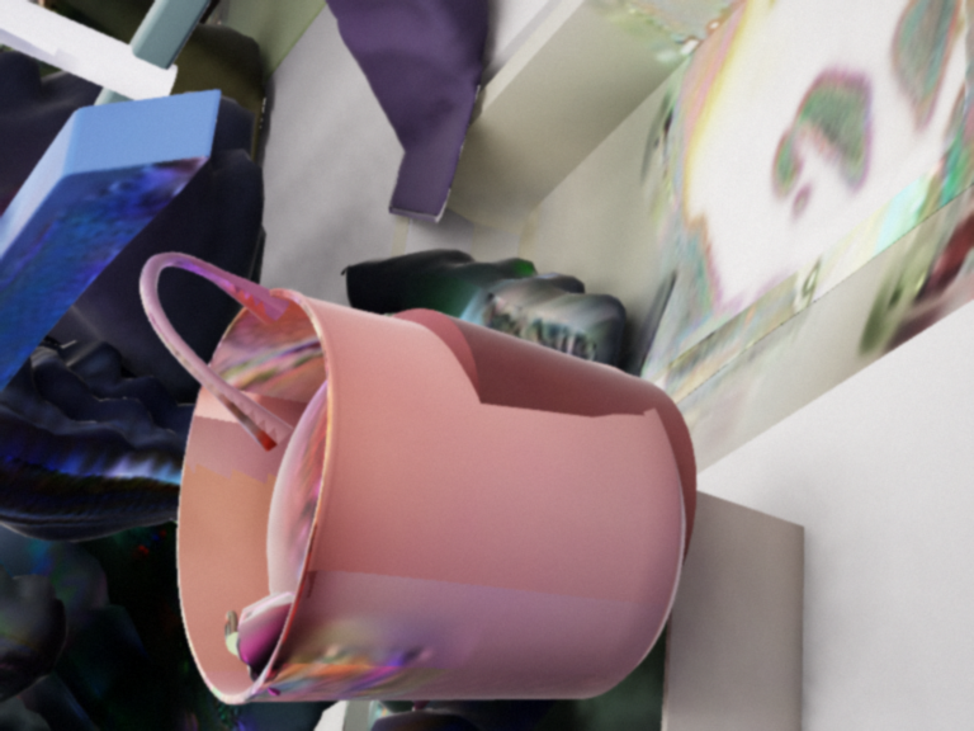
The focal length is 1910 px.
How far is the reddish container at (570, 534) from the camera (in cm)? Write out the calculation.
Physical size ≈ 11.7 cm
Opposite edges: (411, 322), (417, 700)
Apparent size = sqrt((417 - 411)^2 + (700 - 322)^2) = 378 px
Depth = focal length * physical size / apparent size = 1910 * 11.7 / 378 = 59.1 cm
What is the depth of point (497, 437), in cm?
57.2
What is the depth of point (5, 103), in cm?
112.5
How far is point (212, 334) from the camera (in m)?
1.040
